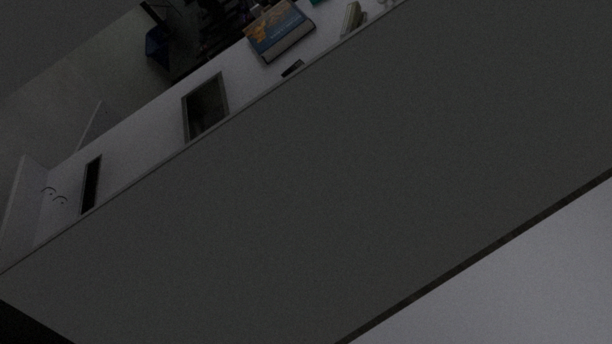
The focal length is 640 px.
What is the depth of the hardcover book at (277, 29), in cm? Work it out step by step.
Actual size ≈ 19.3 cm
Edges: (253, 48), (302, 10)
Size in the image = √((302 - 253)² + (48 - 10)²) = 62 px
Depth = focal length × actual size / size in the image = 640 × 19.3 / 62 = 199.2 cm
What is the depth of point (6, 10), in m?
1.353
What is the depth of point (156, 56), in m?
3.920
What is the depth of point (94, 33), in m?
1.431
